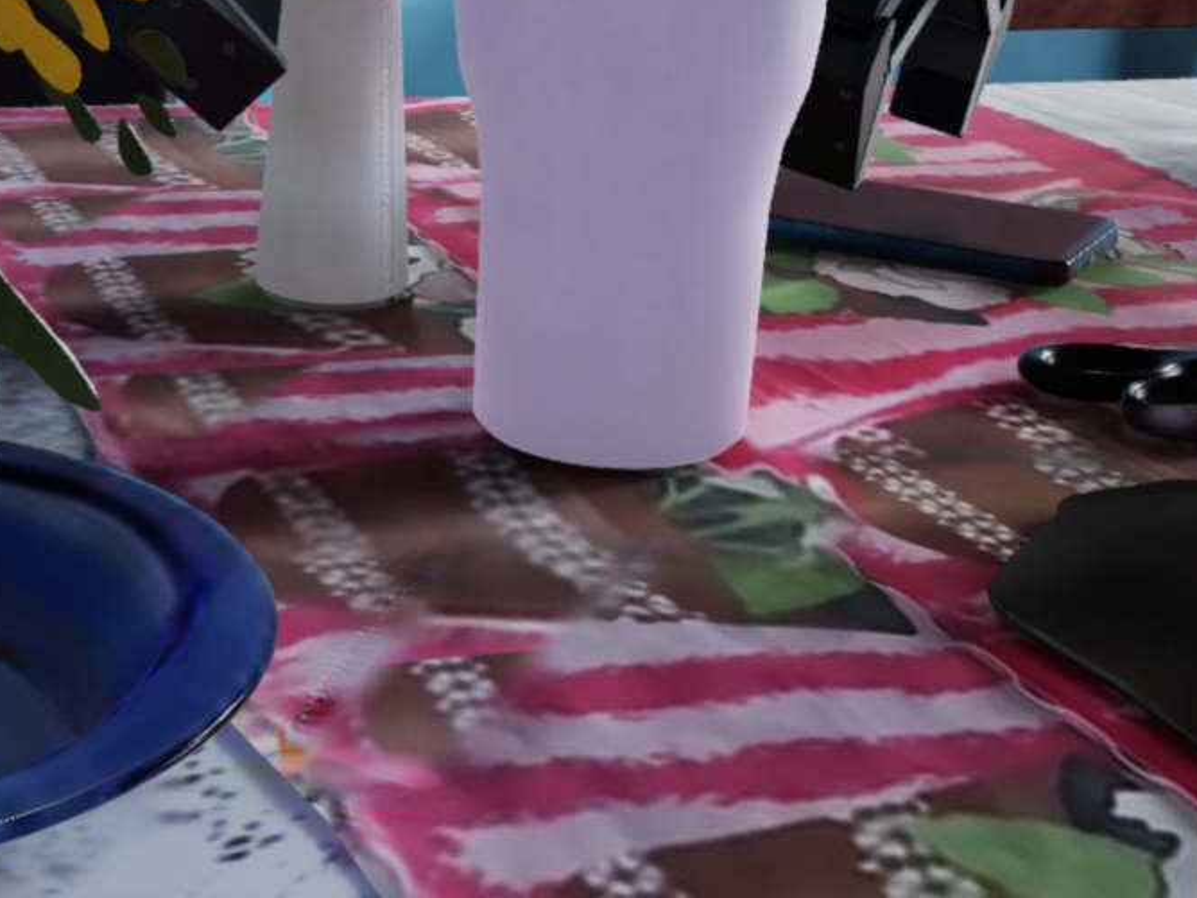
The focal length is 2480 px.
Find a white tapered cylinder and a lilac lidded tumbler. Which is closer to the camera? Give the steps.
White tapered cylinder: pixel (316, 253), depth ≈ 70.5 cm
Lilac lidded tumbler: pixel (610, 94), depth ≈ 55.6 cm
Depths: 55.6 < 70.5
Closer: lilac lidded tumbler
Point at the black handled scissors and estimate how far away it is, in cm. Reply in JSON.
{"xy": [1153, 379], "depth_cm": 65.2}
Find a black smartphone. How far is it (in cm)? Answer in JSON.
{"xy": [930, 214], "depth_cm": 82.2}
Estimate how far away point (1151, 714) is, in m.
0.464
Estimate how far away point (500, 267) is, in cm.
59.2
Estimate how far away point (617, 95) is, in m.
0.556
